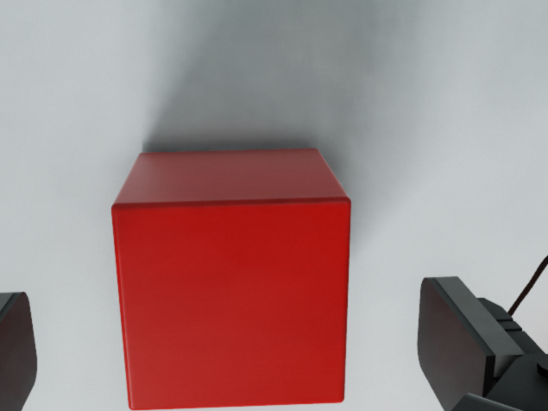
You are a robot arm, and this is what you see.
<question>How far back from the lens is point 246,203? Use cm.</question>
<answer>I'd say 13.8 centimetres.</answer>
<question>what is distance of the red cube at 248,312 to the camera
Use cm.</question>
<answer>It's roughly 14.5 centimetres from the lens.</answer>
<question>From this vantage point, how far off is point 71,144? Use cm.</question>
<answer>18.2 centimetres or so.</answer>
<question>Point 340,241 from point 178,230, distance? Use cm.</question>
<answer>approx 3.4 centimetres</answer>
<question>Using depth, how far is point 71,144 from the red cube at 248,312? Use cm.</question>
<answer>About 7.4 centimetres, straight-line.</answer>
